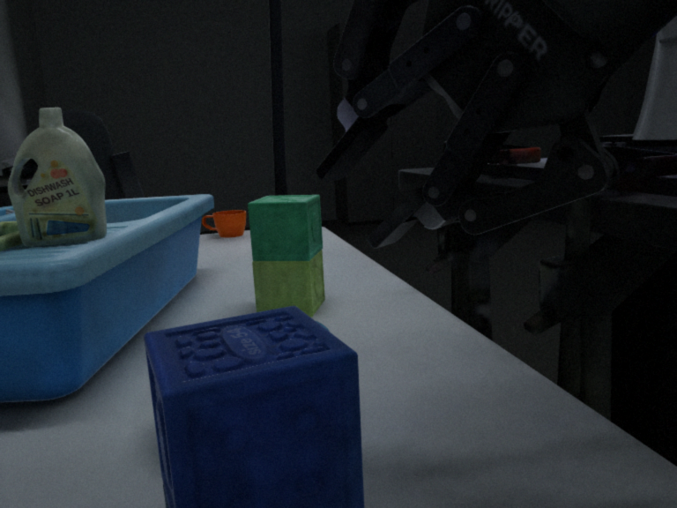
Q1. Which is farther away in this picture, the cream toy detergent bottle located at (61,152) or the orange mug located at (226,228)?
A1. The orange mug.

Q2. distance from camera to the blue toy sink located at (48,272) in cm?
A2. ~33.8 cm.

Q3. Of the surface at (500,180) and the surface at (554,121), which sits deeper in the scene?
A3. The surface at (500,180).

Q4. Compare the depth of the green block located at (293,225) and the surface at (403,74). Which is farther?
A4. The green block located at (293,225).

